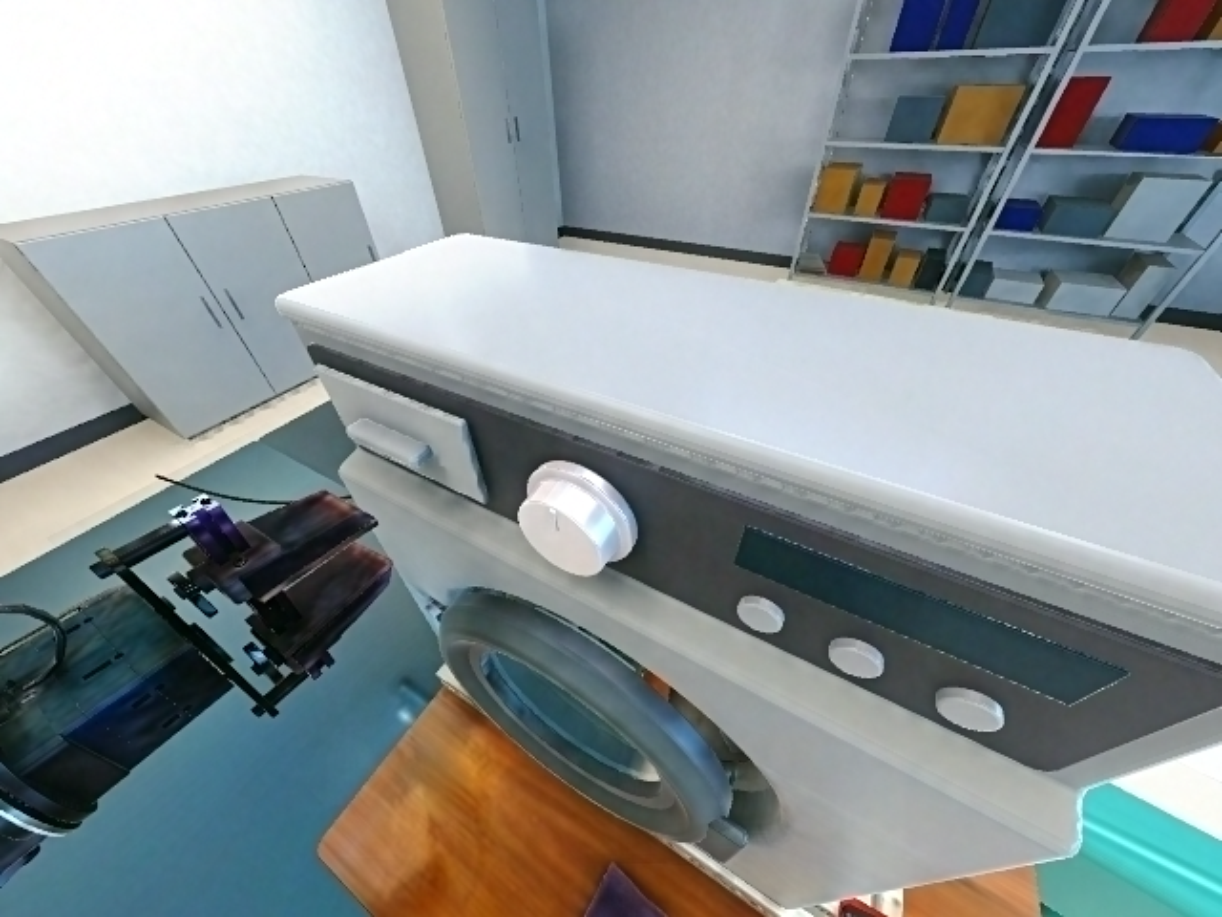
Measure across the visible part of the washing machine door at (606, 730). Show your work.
Actual span ~ 22.3 cm
Edges: (441, 606), (748, 836)
Span in the image = sqrt((748 - 441)**2 + (836 - 606)**2) = 384 px
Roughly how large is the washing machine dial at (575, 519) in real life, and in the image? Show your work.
Actual span ~ 4.9 cm
Edges: (531, 475), (616, 560)
Span in the image = sqrt((616 - 531)**2 + (560 - 475)**2) = 120 px
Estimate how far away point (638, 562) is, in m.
0.179
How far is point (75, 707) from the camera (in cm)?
12.0
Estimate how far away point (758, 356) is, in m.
0.157
